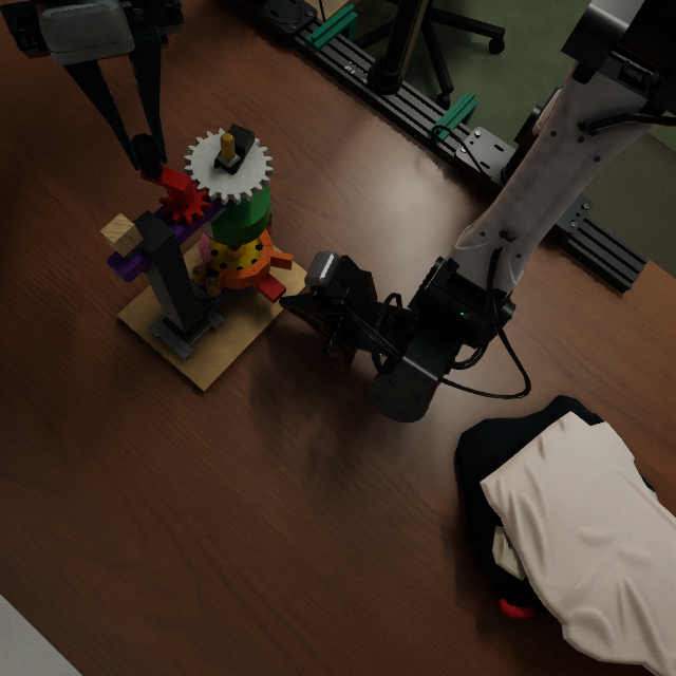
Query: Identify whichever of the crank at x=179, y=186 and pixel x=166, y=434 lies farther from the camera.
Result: That would be pixel x=166, y=434.
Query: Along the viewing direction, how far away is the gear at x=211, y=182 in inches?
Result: The gear at x=211, y=182 sits about 16.2 inches away.
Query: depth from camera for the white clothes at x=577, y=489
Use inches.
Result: It's roughly 19.8 inches from the lens.
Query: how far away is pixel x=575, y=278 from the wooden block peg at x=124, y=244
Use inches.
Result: I get 23.5 inches.
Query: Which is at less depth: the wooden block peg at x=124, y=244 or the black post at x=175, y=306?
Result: That would be the wooden block peg.
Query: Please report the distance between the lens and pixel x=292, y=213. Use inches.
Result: Approximately 26.4 inches.
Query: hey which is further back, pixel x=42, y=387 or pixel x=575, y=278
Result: Pixel x=575, y=278, by depth.
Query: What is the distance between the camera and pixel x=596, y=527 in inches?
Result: I'd say 19.5 inches.
